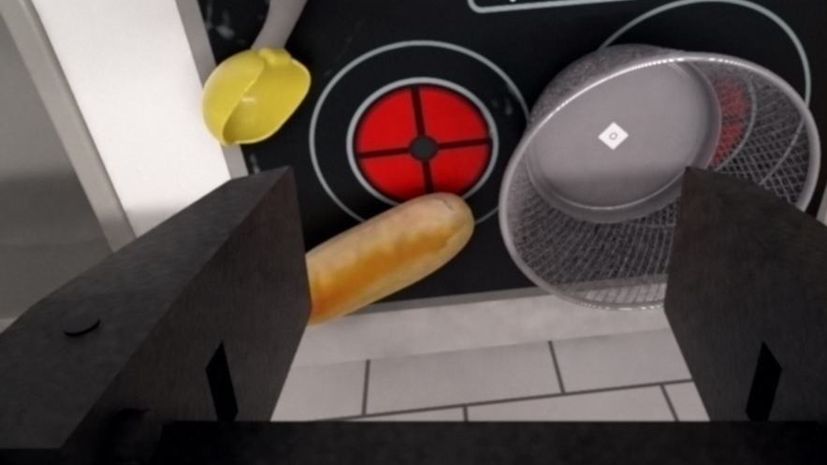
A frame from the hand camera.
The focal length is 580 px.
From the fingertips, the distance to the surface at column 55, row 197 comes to 333 mm.
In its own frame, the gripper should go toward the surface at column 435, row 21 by 19 mm to the left and 4 mm up.
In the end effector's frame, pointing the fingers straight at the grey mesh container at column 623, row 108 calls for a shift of 64 mm to the right and 36 mm down.
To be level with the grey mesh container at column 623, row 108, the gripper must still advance 177 mm.
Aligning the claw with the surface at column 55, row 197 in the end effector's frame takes 236 mm to the left and 99 mm down.
